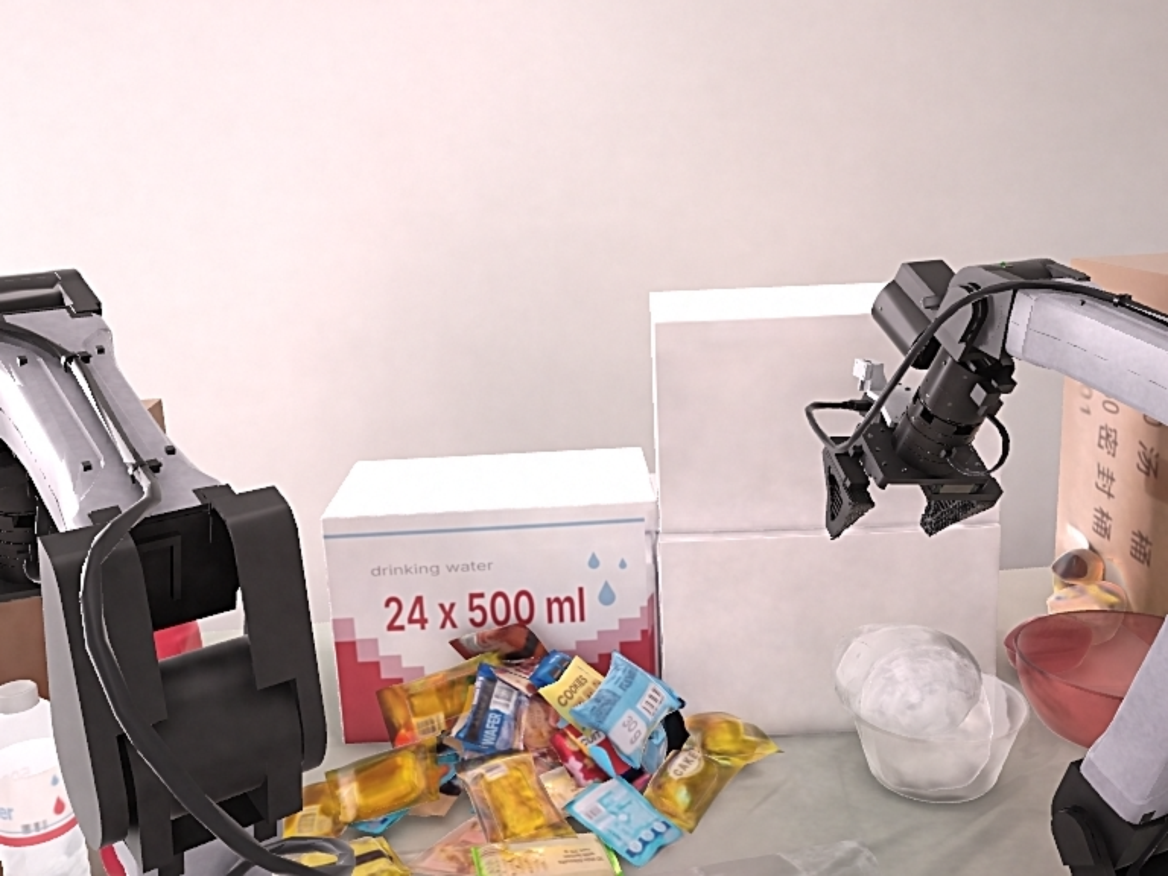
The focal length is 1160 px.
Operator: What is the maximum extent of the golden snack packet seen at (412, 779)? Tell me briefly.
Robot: Maybe 9.6 cm.
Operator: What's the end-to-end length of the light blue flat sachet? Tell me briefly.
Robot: About 9.3 cm.
